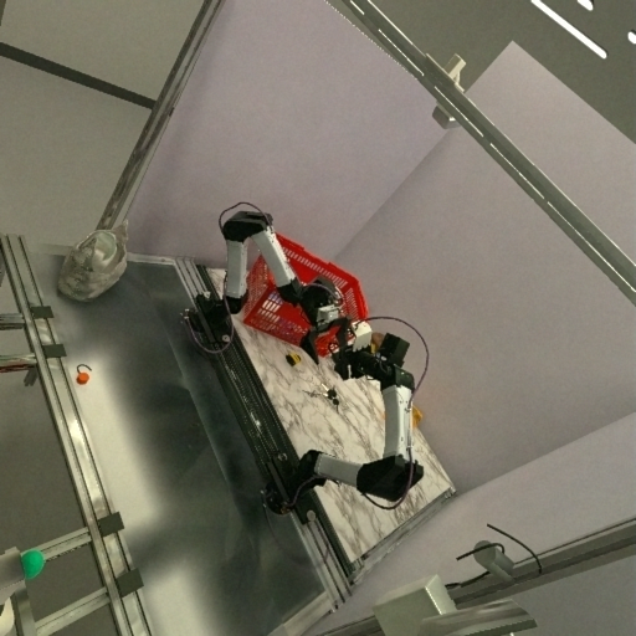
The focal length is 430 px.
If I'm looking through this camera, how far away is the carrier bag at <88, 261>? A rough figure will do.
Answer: 1.1 m
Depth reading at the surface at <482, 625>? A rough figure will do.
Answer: 0.4 m
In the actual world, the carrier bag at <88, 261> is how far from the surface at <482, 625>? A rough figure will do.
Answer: 1.1 m
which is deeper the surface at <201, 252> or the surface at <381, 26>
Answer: The surface at <201, 252>
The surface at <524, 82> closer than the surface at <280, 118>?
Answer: Nope
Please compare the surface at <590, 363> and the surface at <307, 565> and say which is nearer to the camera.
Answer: The surface at <307, 565>
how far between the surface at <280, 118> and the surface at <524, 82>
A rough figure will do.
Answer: 0.9 m
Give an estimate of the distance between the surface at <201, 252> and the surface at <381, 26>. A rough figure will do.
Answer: 1.1 m
